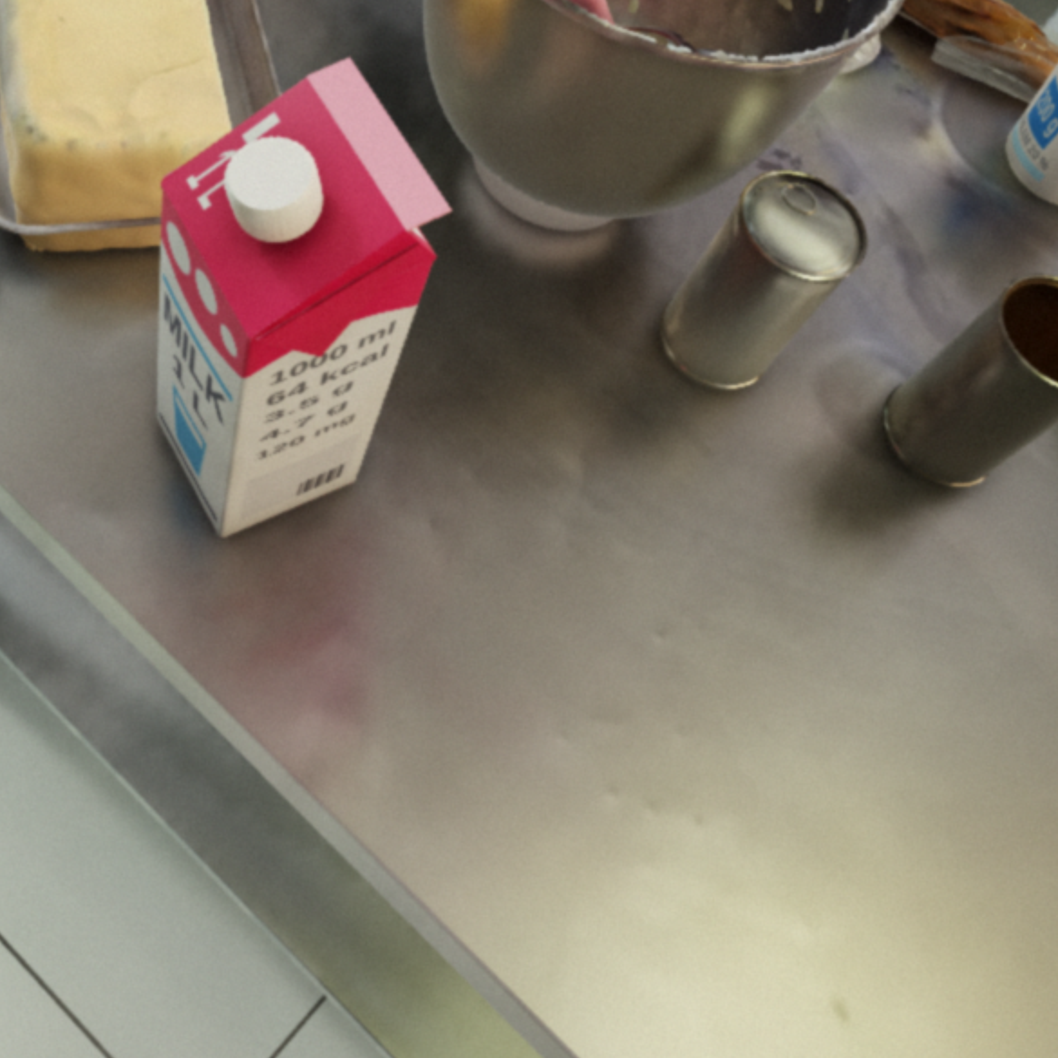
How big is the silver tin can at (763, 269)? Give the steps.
Real size ≈ 12.1 cm
Endpoints: (676, 368), (836, 188)
Size in pixels = √((836 − 676)² + (368 − 188)²) = 241 px
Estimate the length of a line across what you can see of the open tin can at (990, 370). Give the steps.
Real size ≈ 6.3 cm
Endpoints: (957, 334), (1047, 431)
Size in pixels = √((1047 − 957)² + (431 − 334)²) = 132 px
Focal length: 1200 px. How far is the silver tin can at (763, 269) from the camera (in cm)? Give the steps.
Depth = focal length × real size / size in pixels = 1200 × 12.1 / 241 = 60.2 cm
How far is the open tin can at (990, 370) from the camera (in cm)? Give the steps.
Depth = focal length × real size / size in pixels = 1200 × 6.3 / 132 = 57.3 cm
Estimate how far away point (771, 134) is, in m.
0.55
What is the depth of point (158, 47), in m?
0.59
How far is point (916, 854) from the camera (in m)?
0.55
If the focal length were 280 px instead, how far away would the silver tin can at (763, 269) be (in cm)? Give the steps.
Depth = focal length × real size / size in pixels = 280 × 12.1 / 241 = 14.1 cm
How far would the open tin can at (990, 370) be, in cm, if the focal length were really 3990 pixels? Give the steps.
Depth = focal length × real size / size in pixels = 3990 × 6.3 / 132 = 190.4 cm
